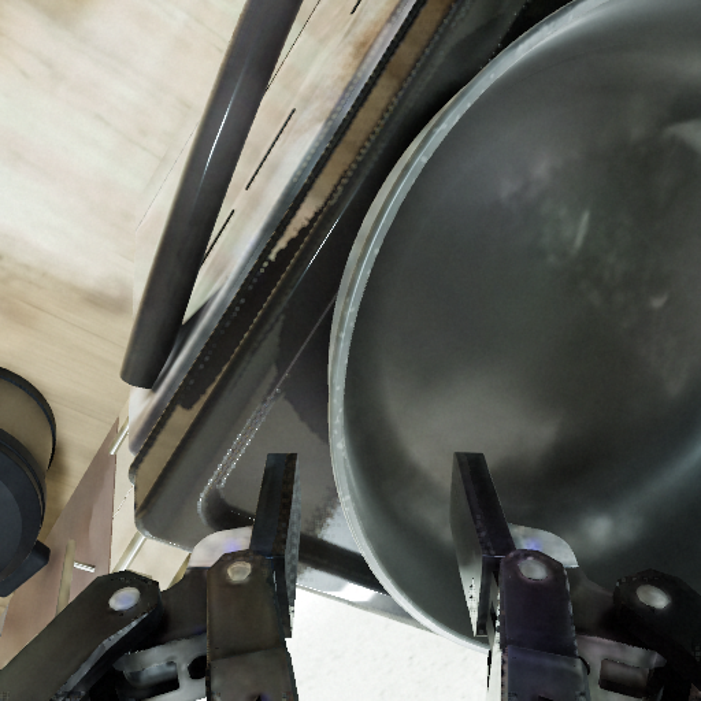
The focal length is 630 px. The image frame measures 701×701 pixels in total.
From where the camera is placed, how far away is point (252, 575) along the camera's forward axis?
10.9cm

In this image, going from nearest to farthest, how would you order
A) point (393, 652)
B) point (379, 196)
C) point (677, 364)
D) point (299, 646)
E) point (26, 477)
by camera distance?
point (379, 196) → point (677, 364) → point (299, 646) → point (393, 652) → point (26, 477)

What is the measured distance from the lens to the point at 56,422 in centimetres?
117.4

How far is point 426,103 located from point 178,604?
0.635 ft

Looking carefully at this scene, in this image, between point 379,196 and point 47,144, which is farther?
point 47,144

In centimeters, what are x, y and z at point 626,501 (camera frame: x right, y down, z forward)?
(14.5, 8.0, 33.0)

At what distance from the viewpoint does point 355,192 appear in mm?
238

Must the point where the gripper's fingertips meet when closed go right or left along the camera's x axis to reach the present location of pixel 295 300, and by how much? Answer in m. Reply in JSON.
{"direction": "left", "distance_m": 0.028}

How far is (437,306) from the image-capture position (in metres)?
0.260

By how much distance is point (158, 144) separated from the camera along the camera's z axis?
3.475 feet

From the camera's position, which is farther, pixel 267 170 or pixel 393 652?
pixel 393 652

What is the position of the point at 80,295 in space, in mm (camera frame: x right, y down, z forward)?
(-479, -98, 1107)

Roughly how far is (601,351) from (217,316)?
0.595 feet

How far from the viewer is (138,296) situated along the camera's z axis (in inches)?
20.26

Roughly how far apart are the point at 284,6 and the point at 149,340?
0.548 feet

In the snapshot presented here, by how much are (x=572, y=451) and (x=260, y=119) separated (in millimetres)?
290

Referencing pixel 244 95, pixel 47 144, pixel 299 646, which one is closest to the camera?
pixel 244 95

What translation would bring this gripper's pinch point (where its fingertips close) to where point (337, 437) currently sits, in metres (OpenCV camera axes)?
(-0.011, -0.006, 0.041)

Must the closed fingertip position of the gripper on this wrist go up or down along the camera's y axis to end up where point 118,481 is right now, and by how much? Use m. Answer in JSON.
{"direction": "down", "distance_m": 0.149}

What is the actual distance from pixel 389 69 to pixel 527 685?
0.236 metres

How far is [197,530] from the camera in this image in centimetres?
26.8

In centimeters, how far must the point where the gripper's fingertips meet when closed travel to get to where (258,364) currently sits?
10.6

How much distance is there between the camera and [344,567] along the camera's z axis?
304 mm

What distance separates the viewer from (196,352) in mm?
293

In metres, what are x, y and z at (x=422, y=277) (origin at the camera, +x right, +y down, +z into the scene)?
(0.029, -0.030, 0.253)

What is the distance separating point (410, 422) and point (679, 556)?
0.519 ft

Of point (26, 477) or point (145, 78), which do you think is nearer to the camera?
point (26, 477)
